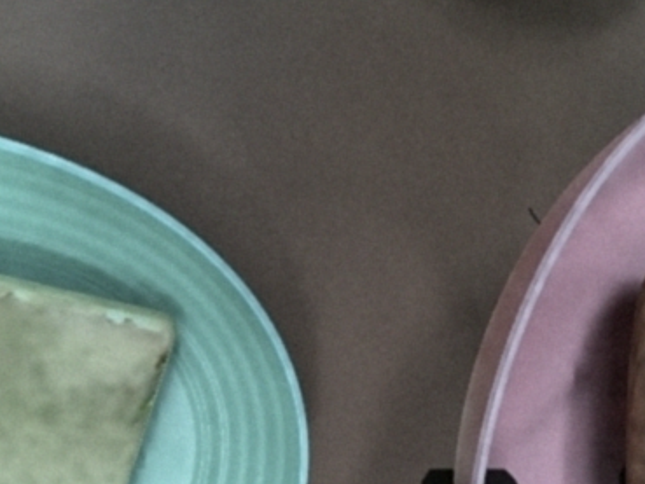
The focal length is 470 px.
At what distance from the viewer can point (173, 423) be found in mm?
172

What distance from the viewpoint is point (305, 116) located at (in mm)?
182

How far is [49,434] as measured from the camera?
14.8 centimetres

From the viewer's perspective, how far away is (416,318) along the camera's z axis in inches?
7.67

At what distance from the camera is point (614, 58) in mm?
209

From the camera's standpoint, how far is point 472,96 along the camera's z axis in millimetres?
195

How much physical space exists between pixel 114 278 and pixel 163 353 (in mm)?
28

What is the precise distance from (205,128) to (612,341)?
14.8cm

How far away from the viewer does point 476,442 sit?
7.5cm

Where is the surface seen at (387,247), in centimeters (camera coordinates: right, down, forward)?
(2.9, 0.3, 19.1)

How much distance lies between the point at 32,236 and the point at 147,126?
1.85 inches

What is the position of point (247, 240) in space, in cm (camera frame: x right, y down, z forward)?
(-2.4, 0.1, 18.0)

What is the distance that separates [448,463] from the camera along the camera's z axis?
0.202 meters

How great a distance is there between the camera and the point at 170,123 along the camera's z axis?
0.174 meters

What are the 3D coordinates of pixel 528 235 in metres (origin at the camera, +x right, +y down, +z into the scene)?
(0.098, -0.003, 0.204)
